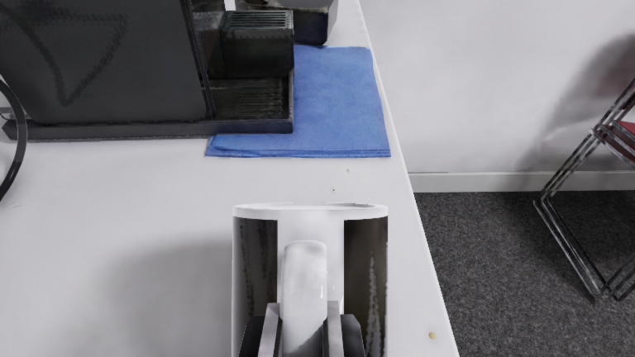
Is the blue cloth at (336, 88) positioned less than 9 inches from the arm's fingertips? True or false? Answer: false
